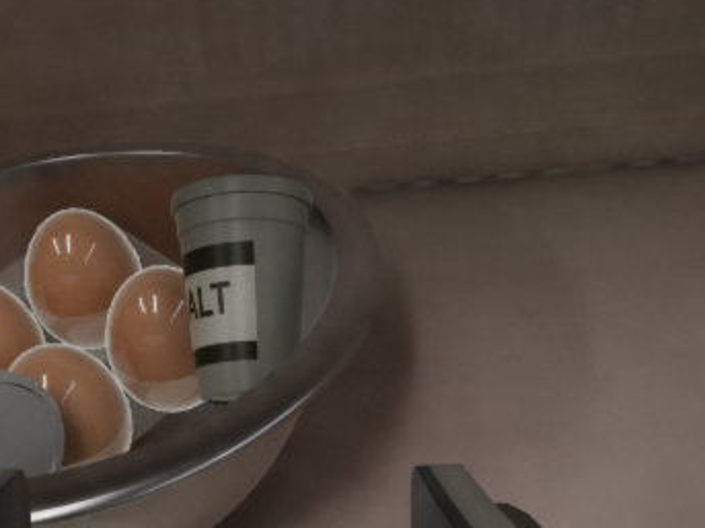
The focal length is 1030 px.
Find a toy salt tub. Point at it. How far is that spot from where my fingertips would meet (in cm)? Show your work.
Where the fingertips would meet: pixel (225, 521), depth ~ 14.4 cm
Toy salt tub: pixel (264, 245), depth ~ 28.8 cm
Forward = object depth - fingertip depth = 28.8 - 14.4 = 14.4 cm
Right of the fingertips ~ 0.3 cm
Down from the fingertips ~ -5.5 cm
Straight-line distance = sqrt(forward**2 + right**2 + down**2) = sqrt(14.4**2 + 0.3**2 + (-5.5)**2) = 15.4 cm
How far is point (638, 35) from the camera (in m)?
0.427
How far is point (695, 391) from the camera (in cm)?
33.5
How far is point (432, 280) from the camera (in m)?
0.406
